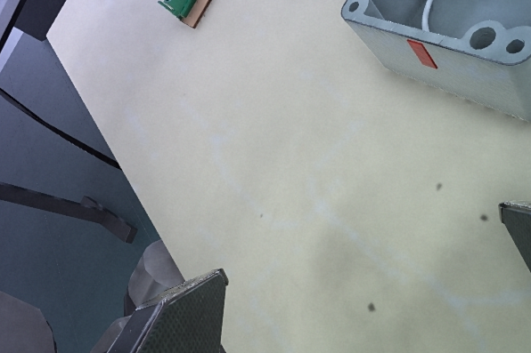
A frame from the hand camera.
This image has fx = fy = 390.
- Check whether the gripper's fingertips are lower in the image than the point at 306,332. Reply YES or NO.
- NO
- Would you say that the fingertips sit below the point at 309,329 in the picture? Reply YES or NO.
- NO
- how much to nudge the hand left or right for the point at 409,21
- right 2.8 centimeters
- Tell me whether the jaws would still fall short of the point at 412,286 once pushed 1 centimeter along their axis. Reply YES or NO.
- YES
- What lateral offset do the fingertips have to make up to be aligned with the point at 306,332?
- left 1.6 centimeters
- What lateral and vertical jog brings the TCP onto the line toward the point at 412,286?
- right 2.4 centimeters / down 3.3 centimeters
